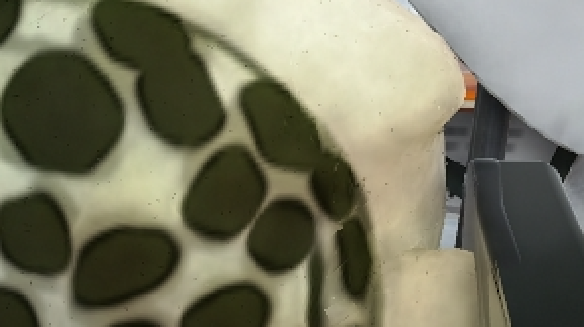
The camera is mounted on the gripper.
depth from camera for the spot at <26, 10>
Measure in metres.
0.077 metres
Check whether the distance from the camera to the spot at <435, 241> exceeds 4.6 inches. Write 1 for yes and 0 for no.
0
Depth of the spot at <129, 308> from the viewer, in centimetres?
7.6 centimetres
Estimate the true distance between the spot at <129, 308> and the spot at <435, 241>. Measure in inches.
1.0 inches
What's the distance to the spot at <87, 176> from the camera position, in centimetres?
7.5 centimetres
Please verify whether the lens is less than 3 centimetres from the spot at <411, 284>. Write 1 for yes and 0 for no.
0
